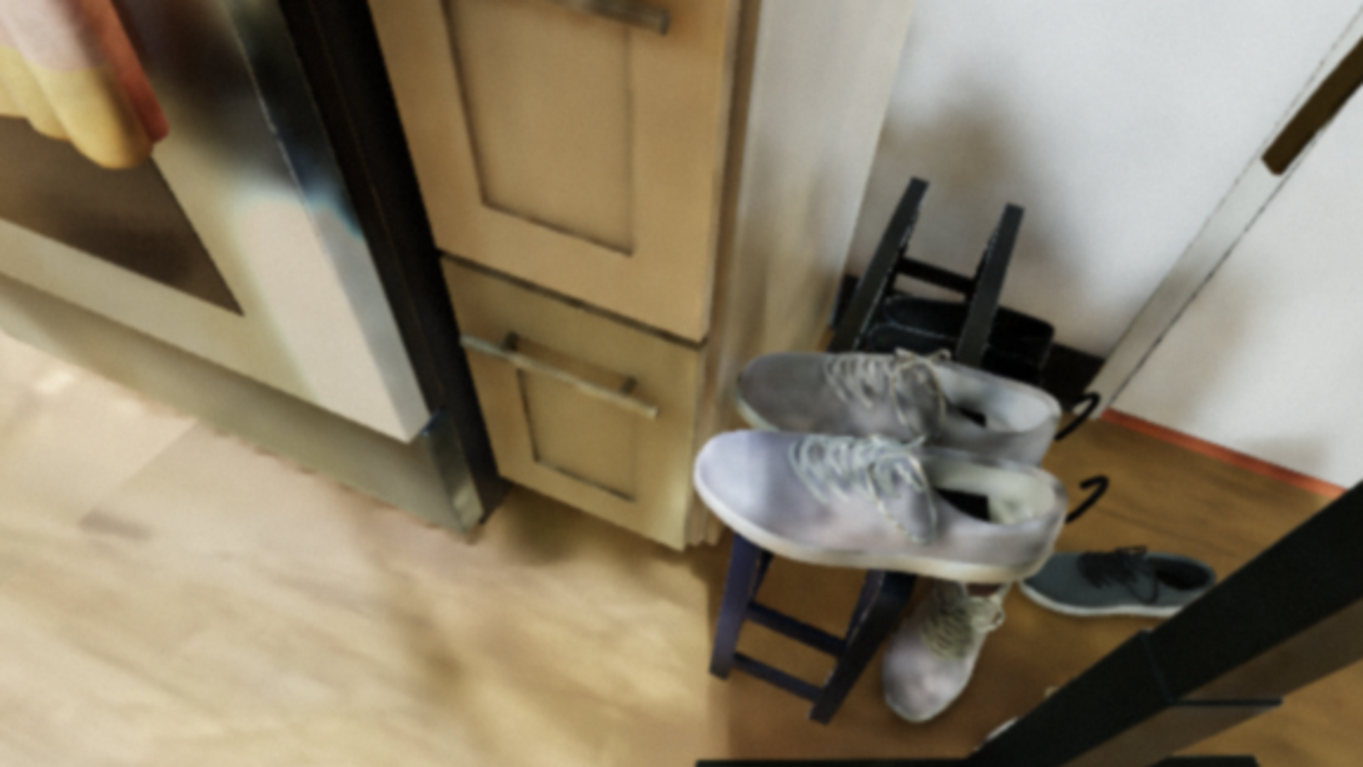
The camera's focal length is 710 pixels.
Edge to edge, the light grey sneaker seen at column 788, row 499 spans 0.11 m.
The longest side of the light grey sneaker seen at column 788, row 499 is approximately 0.29 m.
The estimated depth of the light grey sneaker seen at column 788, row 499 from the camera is 0.55 m.
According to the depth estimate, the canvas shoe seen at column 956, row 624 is 0.84 m from the camera.
